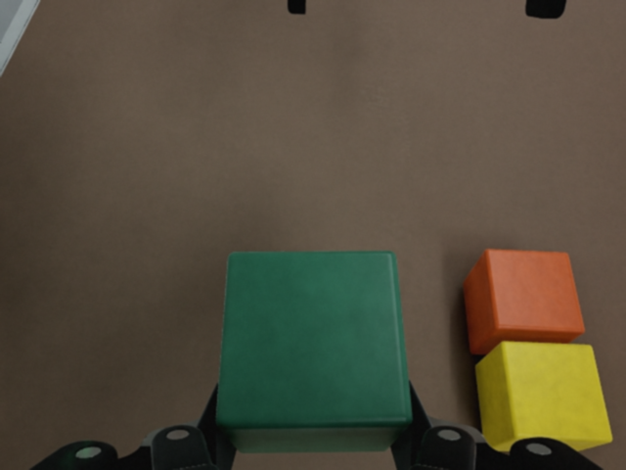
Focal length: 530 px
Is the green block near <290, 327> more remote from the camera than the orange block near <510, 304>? No.
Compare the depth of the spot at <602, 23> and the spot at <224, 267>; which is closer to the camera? The spot at <224, 267>.
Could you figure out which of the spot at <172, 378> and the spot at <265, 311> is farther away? The spot at <172, 378>.
